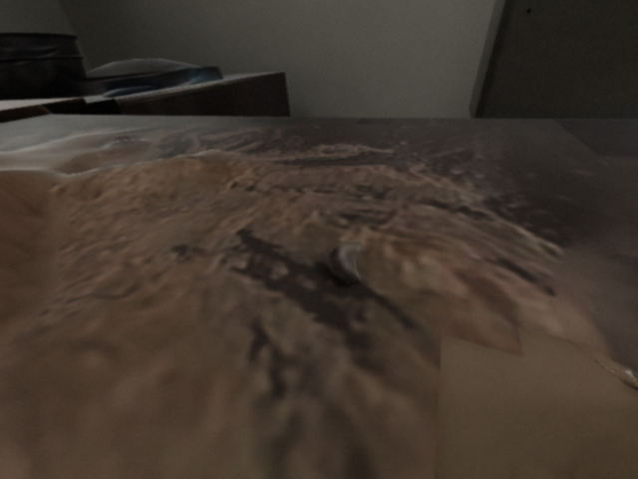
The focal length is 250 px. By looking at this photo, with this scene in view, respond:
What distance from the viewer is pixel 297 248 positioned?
0.09 m

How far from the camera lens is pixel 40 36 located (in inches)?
29.16

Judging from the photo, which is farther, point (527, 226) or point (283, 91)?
point (283, 91)

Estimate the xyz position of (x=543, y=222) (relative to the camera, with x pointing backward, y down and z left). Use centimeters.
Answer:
(-9.5, -0.7, -8.5)

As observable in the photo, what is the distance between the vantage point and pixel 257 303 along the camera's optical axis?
7.3 cm

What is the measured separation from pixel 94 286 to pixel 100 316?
0.96 inches

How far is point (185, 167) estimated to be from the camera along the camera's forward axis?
14.8cm

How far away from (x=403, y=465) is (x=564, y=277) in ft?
0.23

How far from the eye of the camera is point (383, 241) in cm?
8.9

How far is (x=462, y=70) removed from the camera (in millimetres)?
1210

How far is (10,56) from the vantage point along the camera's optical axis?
0.71 meters

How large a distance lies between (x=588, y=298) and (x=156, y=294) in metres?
0.12

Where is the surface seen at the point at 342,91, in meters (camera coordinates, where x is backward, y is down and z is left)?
(-1.470, -0.862, -0.136)

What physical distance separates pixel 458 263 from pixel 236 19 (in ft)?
6.49

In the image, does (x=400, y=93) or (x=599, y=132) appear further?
(x=400, y=93)

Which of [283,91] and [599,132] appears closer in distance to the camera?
[599,132]

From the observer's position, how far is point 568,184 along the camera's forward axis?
0.387 feet
